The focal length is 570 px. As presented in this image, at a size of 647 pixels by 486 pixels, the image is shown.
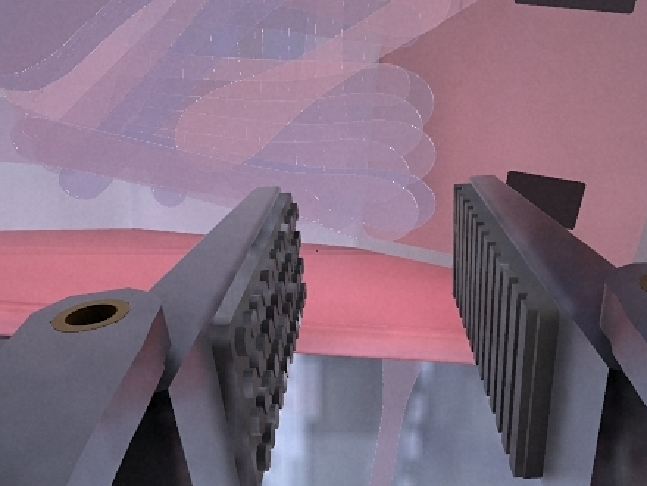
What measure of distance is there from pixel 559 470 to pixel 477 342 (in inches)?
1.21

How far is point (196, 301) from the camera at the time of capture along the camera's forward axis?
0.061 m

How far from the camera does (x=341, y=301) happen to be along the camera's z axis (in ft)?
0.554

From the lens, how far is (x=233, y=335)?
0.058m

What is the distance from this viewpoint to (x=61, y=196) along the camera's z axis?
0.685 ft

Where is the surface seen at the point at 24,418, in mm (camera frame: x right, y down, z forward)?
(-18, 11, 35)

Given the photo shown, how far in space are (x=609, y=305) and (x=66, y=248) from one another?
182 millimetres

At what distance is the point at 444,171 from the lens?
8.00 inches

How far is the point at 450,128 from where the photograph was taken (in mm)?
199

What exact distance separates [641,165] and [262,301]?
157mm

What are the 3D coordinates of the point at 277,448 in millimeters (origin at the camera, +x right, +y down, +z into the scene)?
(-25, 116, 309)

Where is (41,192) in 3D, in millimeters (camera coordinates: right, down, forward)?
(-94, -15, 206)

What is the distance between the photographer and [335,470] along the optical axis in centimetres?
31.4

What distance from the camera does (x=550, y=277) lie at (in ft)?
0.192

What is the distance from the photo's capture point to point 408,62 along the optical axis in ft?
0.658
